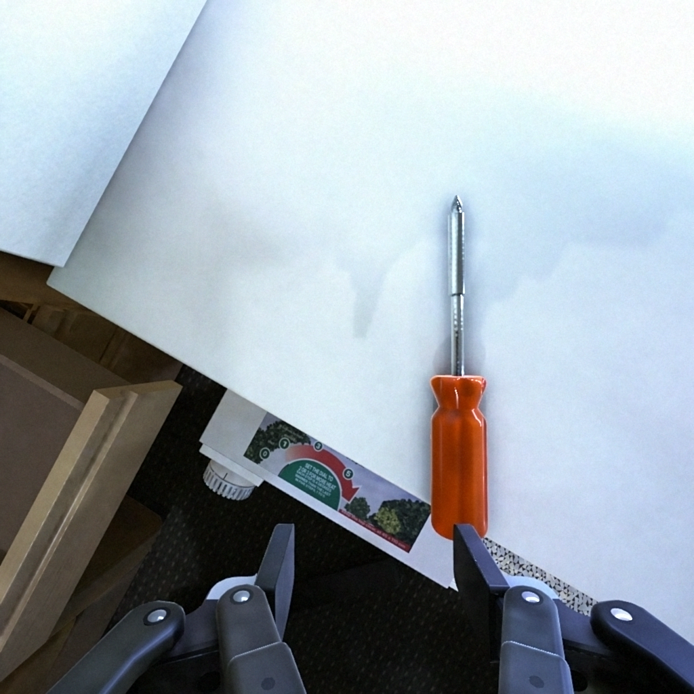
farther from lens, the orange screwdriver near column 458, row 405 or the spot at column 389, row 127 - The spot at column 389, row 127.
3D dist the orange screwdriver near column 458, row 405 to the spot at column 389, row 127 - 175 mm.
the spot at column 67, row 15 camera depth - 181 mm.
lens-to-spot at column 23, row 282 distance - 535 mm.
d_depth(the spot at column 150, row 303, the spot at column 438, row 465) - 37 mm.
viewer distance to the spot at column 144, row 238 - 245 mm.
